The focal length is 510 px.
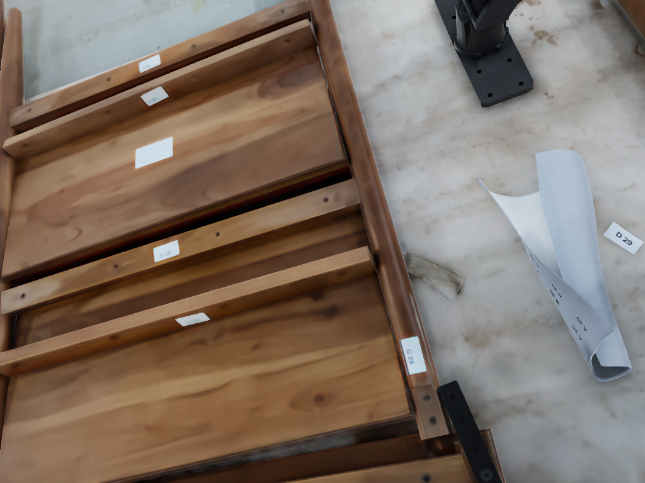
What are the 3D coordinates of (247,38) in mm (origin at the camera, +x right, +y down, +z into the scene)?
(-114, -310, 778)

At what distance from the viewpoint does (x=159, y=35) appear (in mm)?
908

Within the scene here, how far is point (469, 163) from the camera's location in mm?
649

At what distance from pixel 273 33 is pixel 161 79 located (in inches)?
7.23

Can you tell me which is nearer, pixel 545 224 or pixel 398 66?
pixel 545 224

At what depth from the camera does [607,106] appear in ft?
2.046

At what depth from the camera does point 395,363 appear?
55.1cm

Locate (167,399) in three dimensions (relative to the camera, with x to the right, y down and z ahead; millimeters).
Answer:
(-186, 190, 614)

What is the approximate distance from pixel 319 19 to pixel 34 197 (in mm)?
511

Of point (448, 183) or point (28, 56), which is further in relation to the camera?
point (28, 56)

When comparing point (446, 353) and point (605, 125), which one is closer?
point (446, 353)

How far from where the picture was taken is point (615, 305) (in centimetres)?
54.9

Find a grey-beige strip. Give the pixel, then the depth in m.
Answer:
[422, 265], 0.617 m

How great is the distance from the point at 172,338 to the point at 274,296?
0.486ft

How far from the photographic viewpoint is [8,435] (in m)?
0.659

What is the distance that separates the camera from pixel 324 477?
0.532 metres

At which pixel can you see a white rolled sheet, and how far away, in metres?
(569, 233), 0.539 metres

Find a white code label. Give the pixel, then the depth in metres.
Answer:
(630, 244), 0.561 metres

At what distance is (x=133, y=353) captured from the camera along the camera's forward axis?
65.6 cm

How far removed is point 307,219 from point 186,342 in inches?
8.49
